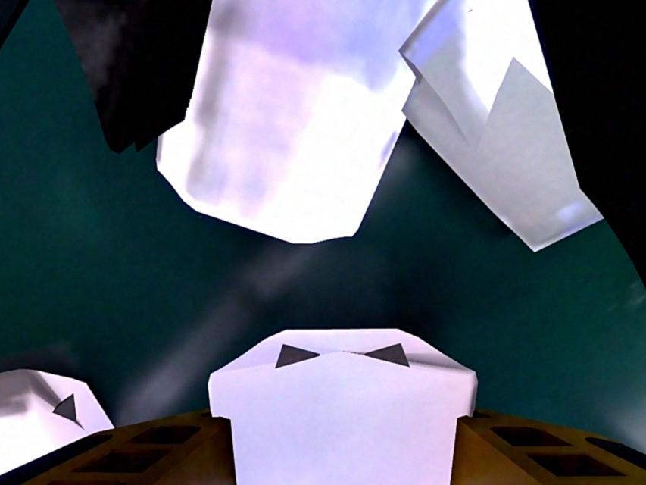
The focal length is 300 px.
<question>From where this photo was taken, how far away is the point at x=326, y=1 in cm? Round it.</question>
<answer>8</answer>
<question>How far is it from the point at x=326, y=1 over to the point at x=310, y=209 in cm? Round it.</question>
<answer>6</answer>
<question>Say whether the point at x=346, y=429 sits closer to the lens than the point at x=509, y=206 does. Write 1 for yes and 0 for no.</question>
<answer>1</answer>
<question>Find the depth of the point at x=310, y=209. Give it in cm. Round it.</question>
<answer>9</answer>
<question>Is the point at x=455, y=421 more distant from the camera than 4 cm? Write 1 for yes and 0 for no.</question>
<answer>1</answer>
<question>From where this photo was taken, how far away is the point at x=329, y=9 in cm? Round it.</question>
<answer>8</answer>
